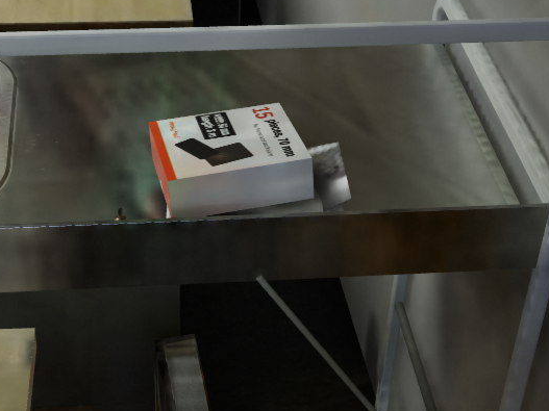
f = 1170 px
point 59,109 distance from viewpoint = 1.54 meters
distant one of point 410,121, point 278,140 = Point 410,121
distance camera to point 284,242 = 1.29 meters
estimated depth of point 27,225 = 1.24 meters
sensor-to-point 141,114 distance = 1.54 meters
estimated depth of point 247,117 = 1.39 meters
